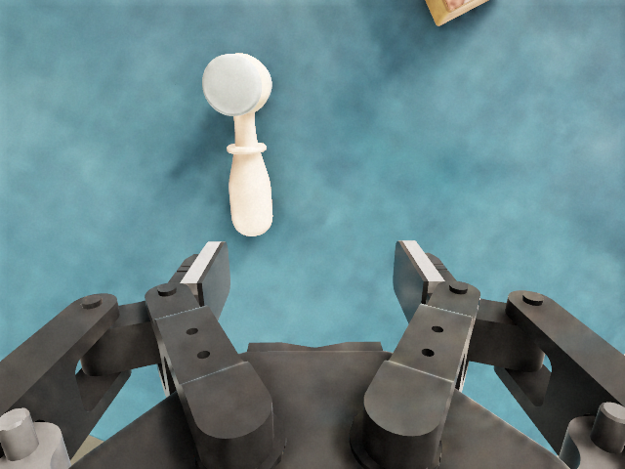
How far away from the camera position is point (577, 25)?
0.938 ft

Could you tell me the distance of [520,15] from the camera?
0.28m

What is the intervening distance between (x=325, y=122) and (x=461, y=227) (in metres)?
0.13

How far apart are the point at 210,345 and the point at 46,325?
4.6cm

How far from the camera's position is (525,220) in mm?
304

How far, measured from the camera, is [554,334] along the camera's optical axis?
9.1 centimetres

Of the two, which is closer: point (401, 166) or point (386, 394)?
point (386, 394)

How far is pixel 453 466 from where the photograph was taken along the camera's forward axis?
60mm

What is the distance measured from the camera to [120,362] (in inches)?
4.16

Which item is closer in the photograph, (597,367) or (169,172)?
(597,367)

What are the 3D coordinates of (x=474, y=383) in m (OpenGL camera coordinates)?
(0.134, -0.123, -0.321)

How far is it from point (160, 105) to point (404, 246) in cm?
23.0

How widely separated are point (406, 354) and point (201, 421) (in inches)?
1.57

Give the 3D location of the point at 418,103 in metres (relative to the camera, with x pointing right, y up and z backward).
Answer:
(0.080, 0.099, -0.291)

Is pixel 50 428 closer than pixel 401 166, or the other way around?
pixel 50 428

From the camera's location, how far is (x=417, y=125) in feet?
0.96

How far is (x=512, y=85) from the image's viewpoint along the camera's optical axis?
29.1cm
